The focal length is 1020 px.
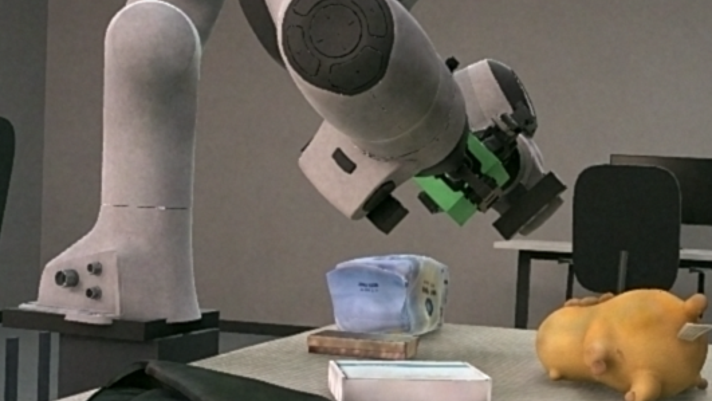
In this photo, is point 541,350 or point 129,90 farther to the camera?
point 129,90

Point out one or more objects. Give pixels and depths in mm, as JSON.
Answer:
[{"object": "white box", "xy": [408, 390], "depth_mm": 868}, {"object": "tissue pack", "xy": [413, 299], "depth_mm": 1310}, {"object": "yellow plush toy", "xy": [646, 323], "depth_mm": 914}]

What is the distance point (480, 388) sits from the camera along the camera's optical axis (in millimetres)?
877

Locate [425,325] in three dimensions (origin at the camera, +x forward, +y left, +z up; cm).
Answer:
(133.1, -9.2, -16.4)

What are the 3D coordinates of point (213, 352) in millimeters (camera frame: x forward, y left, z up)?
(1357, 185, -200)

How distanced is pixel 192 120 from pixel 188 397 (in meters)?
0.63

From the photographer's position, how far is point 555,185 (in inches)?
44.09

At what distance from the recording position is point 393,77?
61.9cm

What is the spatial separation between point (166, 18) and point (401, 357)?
0.47m

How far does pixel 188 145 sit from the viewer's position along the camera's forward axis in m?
1.31

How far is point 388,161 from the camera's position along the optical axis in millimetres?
736

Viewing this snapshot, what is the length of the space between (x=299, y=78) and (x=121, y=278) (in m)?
0.70

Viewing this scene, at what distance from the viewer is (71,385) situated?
128.6cm

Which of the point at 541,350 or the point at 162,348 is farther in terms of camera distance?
the point at 162,348

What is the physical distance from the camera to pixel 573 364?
1.00 metres

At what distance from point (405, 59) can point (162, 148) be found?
708mm

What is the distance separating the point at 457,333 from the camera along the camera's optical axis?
4.600ft

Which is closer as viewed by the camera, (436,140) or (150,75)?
(436,140)
